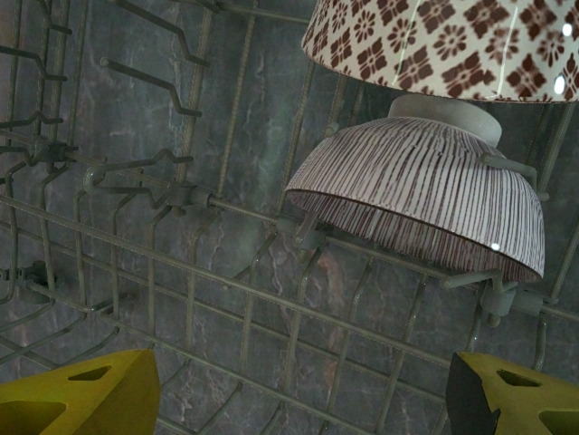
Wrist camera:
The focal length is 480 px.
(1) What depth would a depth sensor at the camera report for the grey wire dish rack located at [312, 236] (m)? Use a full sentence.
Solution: The camera is separated from the grey wire dish rack located at [312, 236] by 0.253 m.
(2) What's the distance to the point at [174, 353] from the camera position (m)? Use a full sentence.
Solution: The range from the camera to the point at [174, 353] is 0.362 m.
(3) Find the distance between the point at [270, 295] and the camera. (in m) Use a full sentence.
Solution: In camera coordinates, the point at [270, 295] has a depth of 0.232 m.
